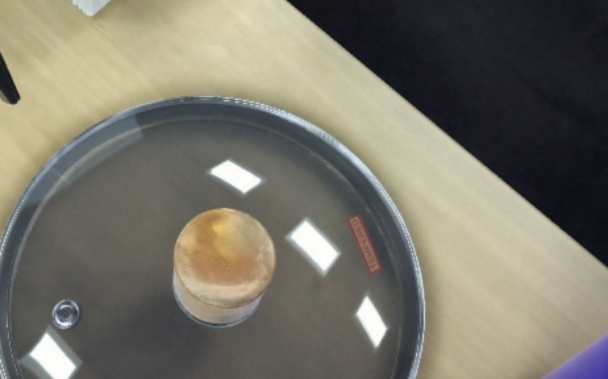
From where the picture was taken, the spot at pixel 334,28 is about 130 cm away.
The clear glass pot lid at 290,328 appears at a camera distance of 35 cm.
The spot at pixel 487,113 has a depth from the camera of 130 cm.
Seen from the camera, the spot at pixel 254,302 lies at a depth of 32 cm.
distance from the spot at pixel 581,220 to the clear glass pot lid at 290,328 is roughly 99 cm
